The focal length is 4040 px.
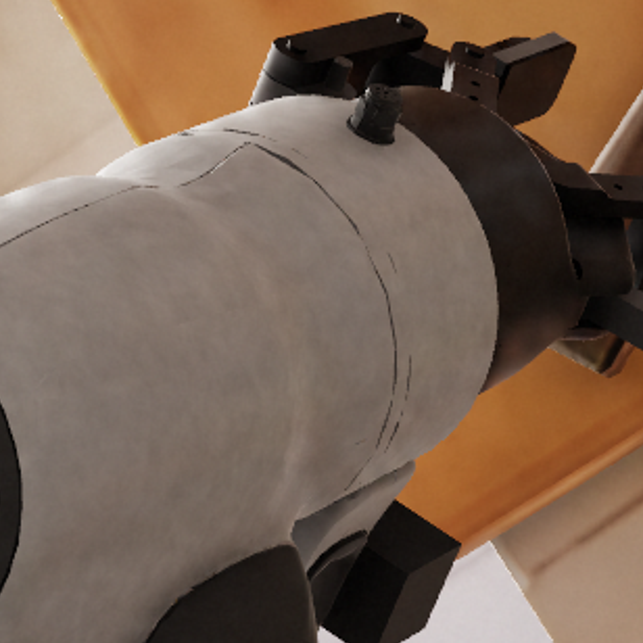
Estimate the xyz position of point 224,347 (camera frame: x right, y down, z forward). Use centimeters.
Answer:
(-1.9, 0.5, 80.3)

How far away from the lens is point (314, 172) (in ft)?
2.818

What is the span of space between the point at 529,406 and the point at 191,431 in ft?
1.080

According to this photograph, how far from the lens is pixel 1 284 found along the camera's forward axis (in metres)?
0.776

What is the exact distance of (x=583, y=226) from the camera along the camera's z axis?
3.159 feet

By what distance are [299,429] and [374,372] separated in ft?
0.091

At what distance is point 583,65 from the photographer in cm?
112.1

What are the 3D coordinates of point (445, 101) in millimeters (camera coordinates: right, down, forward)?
(29, -51, 932)

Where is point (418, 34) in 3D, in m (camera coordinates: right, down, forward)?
(0.025, -0.073, 1.025)

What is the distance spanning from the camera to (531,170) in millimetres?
927

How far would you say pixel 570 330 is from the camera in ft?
3.118

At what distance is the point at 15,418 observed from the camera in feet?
2.494

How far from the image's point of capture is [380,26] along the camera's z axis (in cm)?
102.1

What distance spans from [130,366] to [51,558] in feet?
0.136

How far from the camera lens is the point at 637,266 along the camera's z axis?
989 mm

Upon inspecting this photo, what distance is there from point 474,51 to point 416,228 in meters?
0.163
